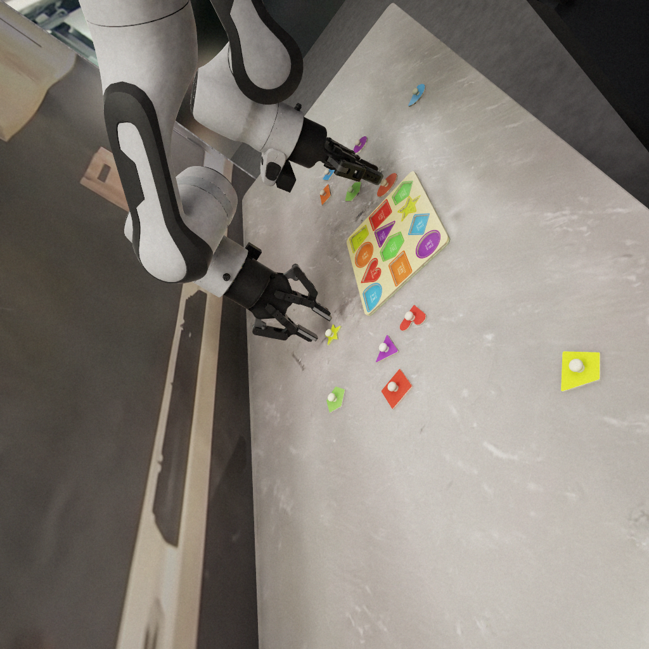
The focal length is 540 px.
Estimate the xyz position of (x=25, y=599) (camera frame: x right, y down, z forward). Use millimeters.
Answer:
(-329, 303, 592)

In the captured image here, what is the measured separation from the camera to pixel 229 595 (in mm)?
766

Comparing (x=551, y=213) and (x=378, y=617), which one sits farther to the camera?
(x=551, y=213)

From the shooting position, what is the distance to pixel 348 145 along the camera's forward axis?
1228 millimetres

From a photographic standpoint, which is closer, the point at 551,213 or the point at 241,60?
the point at 551,213

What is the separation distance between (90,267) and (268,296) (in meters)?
0.40

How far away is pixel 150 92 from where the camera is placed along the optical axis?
1.843 ft

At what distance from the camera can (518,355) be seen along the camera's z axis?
0.60m

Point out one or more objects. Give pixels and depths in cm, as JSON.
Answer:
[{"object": "puzzle board", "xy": [376, 248], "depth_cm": 92.4}]

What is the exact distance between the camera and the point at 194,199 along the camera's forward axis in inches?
27.61

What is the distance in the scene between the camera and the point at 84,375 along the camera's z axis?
85.0 centimetres

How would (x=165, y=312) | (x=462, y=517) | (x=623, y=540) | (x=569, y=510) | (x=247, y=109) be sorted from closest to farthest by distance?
(x=623, y=540), (x=569, y=510), (x=462, y=517), (x=247, y=109), (x=165, y=312)

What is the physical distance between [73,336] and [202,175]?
1.206 feet

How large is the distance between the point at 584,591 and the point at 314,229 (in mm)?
879

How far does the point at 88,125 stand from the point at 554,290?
4.146ft

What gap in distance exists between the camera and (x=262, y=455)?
36.86 inches

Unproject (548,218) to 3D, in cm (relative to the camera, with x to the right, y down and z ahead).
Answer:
(27.2, -12.9, 65.2)

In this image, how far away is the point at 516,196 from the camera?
715 millimetres
